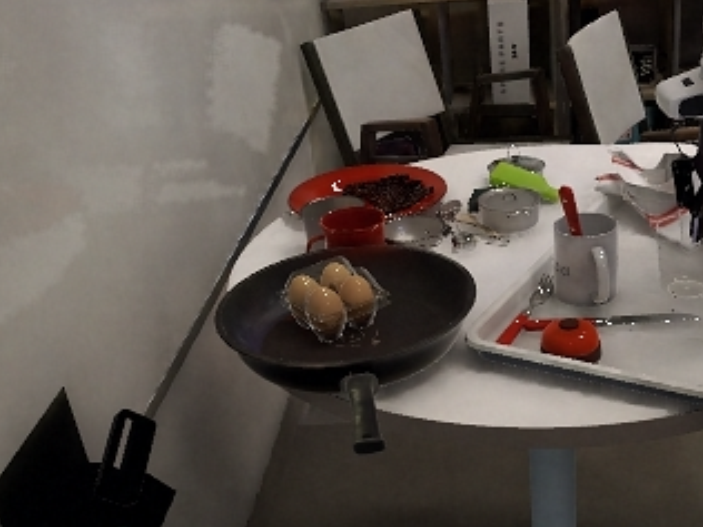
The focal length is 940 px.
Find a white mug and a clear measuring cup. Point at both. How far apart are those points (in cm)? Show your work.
White mug: at (577, 267), depth ≈ 115.2 cm
Clear measuring cup: at (688, 259), depth ≈ 113.7 cm
Difference across the image ≈ 13.3 cm
Depth difference = 115.2 − 113.7 = 1.5 cm
Distance = √(difference across the image² + depth difference²) = √(13.3² + 1.5²) = 13.4 cm
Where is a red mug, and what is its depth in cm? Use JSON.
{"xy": [368, 232], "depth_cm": 125.2}
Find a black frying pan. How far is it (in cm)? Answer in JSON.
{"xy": [439, 316], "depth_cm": 117.9}
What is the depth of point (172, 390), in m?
1.470
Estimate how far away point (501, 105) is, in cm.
277.5
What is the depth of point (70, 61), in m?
1.158
